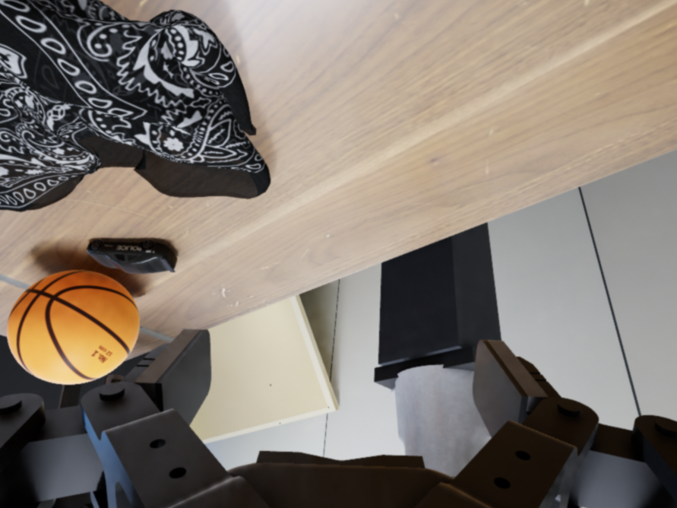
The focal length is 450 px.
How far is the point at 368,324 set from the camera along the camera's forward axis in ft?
5.09

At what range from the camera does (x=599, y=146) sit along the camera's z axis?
0.30 m

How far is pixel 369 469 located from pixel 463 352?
559 mm

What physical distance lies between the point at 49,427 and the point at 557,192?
339mm

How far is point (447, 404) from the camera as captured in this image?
23.64 inches

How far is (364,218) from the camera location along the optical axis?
1.257 ft

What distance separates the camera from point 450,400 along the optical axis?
1.975 ft

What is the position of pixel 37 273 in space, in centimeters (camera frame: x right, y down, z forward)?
(-33.4, 2.2, 51.5)

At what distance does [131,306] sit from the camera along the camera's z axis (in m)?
0.48

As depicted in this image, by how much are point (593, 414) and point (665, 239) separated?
1.15m

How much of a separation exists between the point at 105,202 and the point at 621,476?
1.336ft

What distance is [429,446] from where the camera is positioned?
58.3 centimetres

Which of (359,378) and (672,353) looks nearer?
(672,353)

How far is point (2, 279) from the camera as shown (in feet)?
1.76

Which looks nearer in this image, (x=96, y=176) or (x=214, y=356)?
(x=96, y=176)

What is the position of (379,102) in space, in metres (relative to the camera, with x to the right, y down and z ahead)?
(0.026, -0.094, 0.283)

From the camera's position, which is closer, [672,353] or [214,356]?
[672,353]
